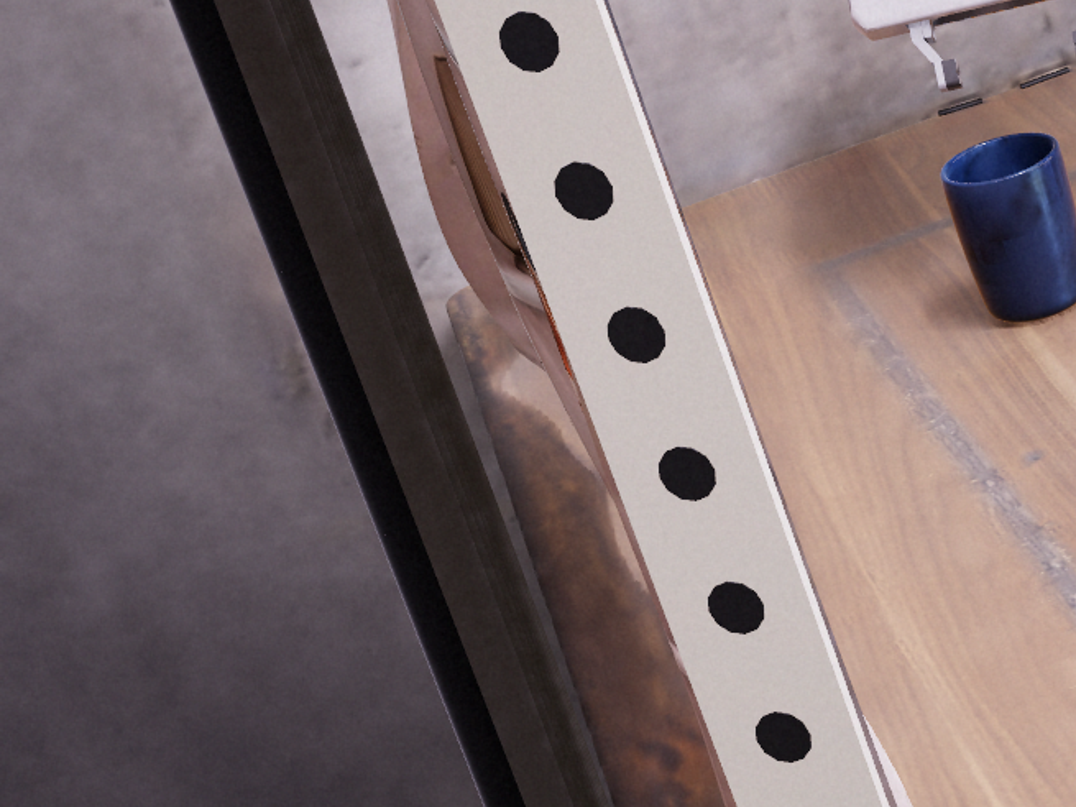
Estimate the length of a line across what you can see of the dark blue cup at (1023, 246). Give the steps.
Actual span ≈ 12.7 cm
Edge pixels: (993, 138), (1044, 318)
Span in the image = √((1044 − 993)² + (318 − 138)²) = 187 px
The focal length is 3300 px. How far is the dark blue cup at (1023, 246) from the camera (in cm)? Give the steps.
Distance from the camera = focal length × actual span / span in the image = 3300 × 12.7 / 187 = 224.1 cm
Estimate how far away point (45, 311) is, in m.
2.498
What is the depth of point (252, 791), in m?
2.663
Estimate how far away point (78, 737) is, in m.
2.619
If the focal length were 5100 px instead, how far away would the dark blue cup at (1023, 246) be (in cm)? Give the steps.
Distance from the camera = focal length × actual span / span in the image = 5100 × 12.7 / 187 = 346.4 cm
